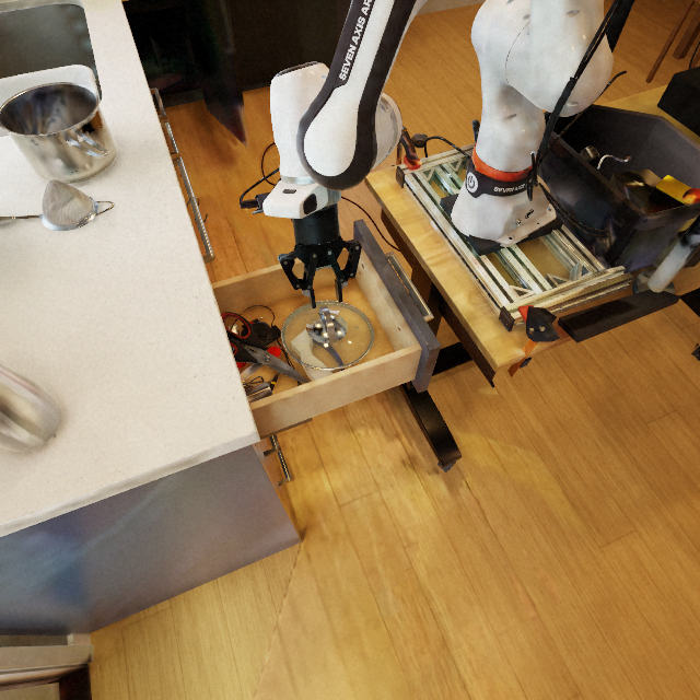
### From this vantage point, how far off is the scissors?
81.6 centimeters

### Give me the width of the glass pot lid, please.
17.1 centimeters

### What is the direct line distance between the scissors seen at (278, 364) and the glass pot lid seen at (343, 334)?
13.0 centimeters

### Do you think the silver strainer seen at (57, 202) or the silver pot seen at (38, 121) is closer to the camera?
the silver strainer

